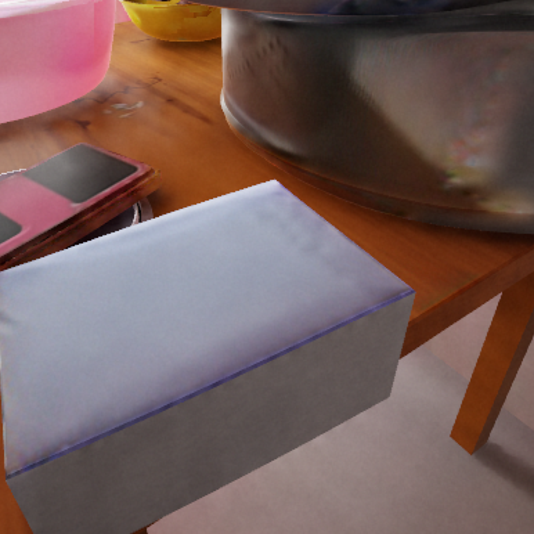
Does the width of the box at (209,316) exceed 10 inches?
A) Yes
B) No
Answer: B)
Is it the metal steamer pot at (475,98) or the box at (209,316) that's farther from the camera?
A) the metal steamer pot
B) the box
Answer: A)
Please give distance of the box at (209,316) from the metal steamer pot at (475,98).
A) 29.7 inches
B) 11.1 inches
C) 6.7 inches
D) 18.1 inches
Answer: C)
